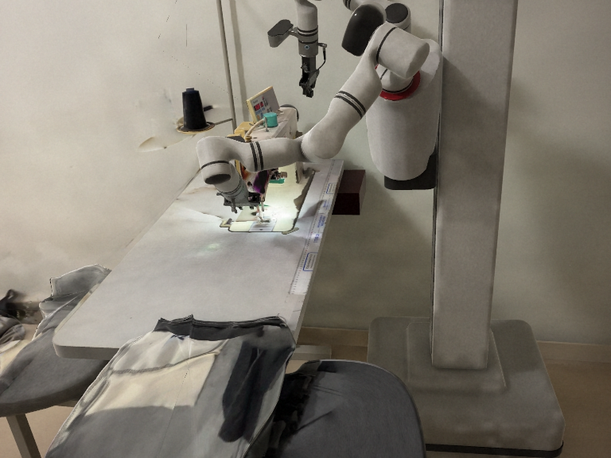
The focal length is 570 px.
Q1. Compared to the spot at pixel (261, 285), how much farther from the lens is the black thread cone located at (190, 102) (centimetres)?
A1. ~54cm.

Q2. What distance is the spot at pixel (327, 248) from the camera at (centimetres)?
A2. ~218cm.

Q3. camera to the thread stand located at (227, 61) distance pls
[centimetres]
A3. ~189cm.

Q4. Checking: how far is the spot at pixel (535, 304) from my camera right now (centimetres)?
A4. ~211cm.

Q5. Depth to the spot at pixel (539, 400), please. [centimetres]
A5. ~158cm.

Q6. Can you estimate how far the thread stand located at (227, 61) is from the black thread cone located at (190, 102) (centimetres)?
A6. ~21cm.

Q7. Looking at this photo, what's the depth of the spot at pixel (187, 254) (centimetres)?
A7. ~143cm.

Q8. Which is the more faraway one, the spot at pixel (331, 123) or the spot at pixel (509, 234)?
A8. The spot at pixel (509, 234).

